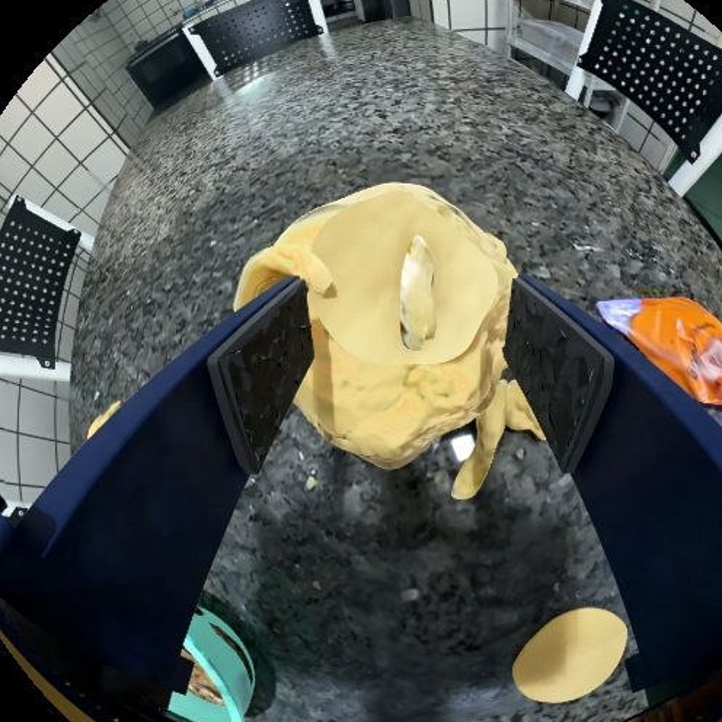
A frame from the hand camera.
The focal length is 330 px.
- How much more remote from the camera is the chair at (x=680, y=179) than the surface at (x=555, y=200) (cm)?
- 3.4 cm
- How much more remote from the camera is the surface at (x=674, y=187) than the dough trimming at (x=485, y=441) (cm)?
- 9.8 cm
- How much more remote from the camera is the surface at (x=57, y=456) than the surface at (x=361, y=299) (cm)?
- 84.7 cm
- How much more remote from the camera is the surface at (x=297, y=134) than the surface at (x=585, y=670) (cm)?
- 20.5 cm
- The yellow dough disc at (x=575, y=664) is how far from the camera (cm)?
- 10.0 cm
